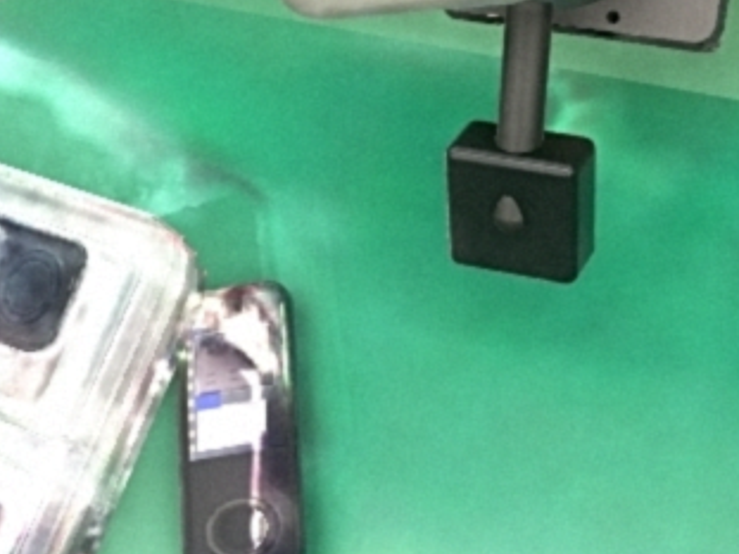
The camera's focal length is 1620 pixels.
The estimated depth of the point at (215, 469) from the camera is 611 millimetres.
The estimated depth of the point at (585, 212) from the camera is 480 millimetres.
The estimated depth of the point at (474, 158) from the camera is 475 millimetres.
The estimated depth of the point at (459, 179) from the camera is 481 millimetres.
The estimated depth of the point at (690, 13) from the camera is 465 millimetres.
